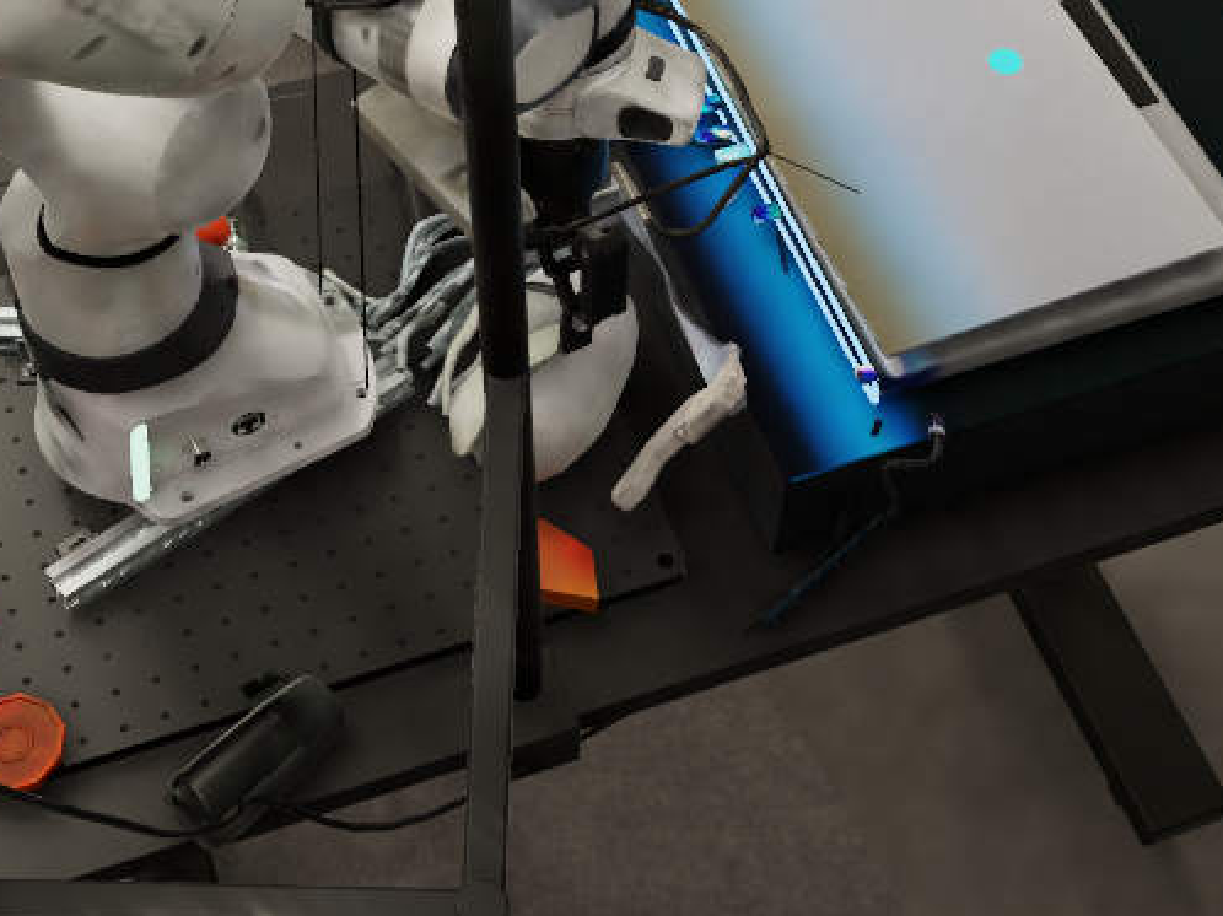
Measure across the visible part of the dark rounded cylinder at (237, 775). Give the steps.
True size ≈ 11.5 cm
Edges: (180, 824), (333, 696)
Size in the image = √((333 - 180)² + (824 - 696)²) = 199 px
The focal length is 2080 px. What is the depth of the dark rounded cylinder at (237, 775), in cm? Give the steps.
Distance from the camera = focal length × true size / size in the image = 2080 × 11.5 / 199 = 120.2 cm
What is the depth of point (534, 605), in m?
1.194
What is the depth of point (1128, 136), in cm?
141.3
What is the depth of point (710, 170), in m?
1.143
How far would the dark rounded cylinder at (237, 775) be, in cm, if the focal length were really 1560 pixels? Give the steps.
Distance from the camera = focal length × true size / size in the image = 1560 × 11.5 / 199 = 90.2 cm
